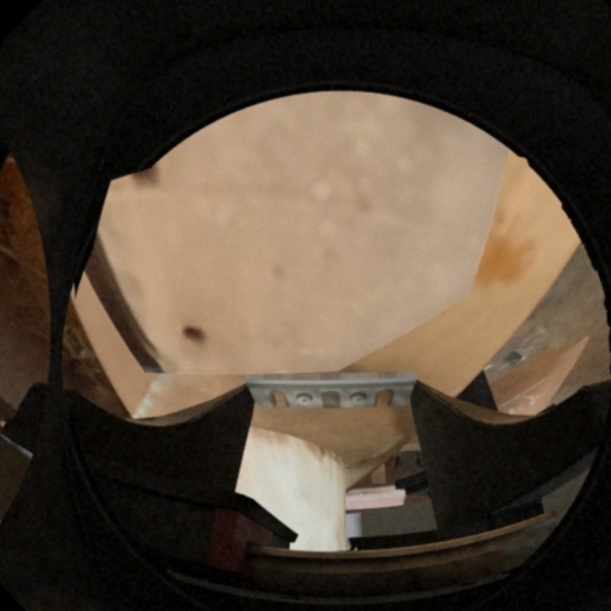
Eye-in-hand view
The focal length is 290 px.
For the grey slotted metal blade at column 304, row 387 versus the point at column 404, row 331, closer to the camera is the point at column 404, row 331.
For the point at column 515, row 479 versus the point at column 453, row 15, closer to the camera is the point at column 453, row 15.
For the point at column 178, row 222 versus the point at column 246, row 388, closer to the camera is the point at column 178, row 222.
For the point at column 155, row 230 versus the point at column 196, row 358, closer to the camera is the point at column 155, row 230.
The grey slotted metal blade at column 304, row 387 and the point at column 196, row 358 sit about 0.072 metres from each other.
As the crow flies, the point at column 515, row 479 to the point at column 246, row 388 is 0.123 metres.
